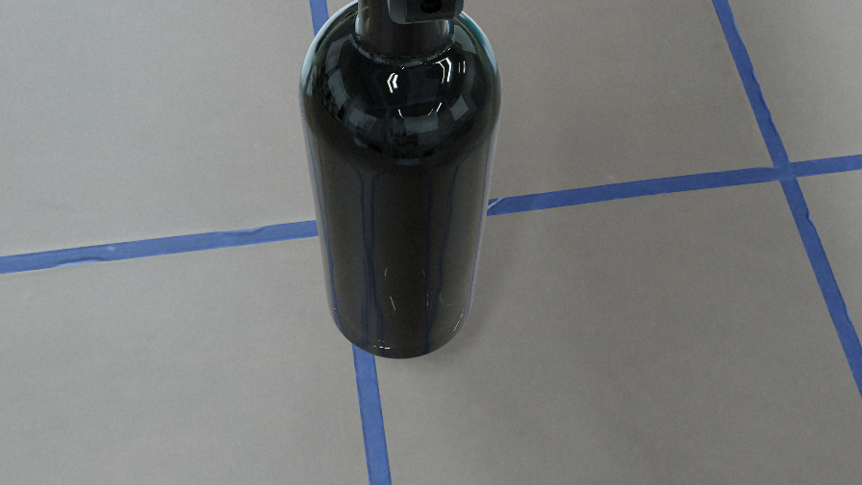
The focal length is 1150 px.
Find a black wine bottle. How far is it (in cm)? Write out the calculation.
Pixel: (364, 134)
Edge pixels: (298, 92), (500, 122)
Apparent size = sqrt((500 - 298)**2 + (122 - 92)**2) = 204 px
Physical size ~ 6.9 cm
Depth = focal length * physical size / apparent size = 1150 * 6.9 / 204 = 38.9 cm
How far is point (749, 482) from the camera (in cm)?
53.2
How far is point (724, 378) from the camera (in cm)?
56.1
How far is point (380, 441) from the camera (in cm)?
53.0
